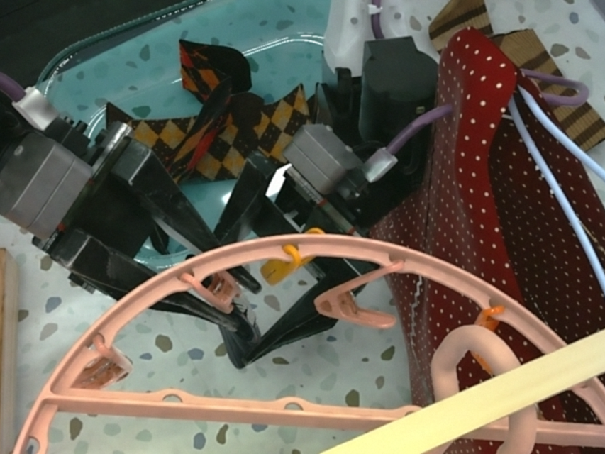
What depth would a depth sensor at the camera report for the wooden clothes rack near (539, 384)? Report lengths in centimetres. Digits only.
28.4

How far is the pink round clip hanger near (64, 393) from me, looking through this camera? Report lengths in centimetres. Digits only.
44.7

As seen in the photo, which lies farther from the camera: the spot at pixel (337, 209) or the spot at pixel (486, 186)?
spot at pixel (337, 209)

